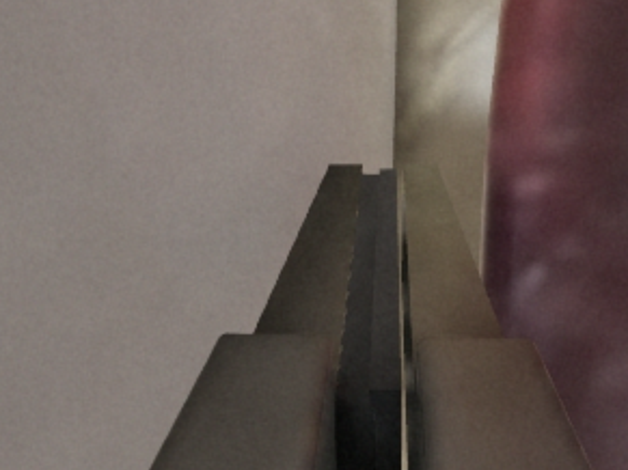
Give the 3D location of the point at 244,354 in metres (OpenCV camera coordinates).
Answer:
(-0.004, 0.007, 0.038)

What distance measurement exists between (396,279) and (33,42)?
0.103 ft

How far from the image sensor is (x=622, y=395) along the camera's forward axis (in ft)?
0.222

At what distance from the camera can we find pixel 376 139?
120mm

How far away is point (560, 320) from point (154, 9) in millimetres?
49

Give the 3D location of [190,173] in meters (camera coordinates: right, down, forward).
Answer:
(-0.011, -0.006, 0.062)

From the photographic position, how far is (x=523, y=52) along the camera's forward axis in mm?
65

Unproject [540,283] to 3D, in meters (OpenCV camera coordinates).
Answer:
(0.024, 0.005, 0.069)

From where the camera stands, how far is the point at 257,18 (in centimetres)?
7.1

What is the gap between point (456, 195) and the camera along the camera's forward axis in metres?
0.130

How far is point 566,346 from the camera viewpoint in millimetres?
69

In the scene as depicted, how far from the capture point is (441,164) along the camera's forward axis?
12.9 centimetres

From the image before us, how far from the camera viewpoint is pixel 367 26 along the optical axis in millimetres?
108

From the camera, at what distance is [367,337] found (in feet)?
0.158

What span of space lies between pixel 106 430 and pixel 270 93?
0.039 meters

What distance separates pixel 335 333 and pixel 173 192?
0.021 m

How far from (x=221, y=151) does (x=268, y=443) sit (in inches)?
1.58
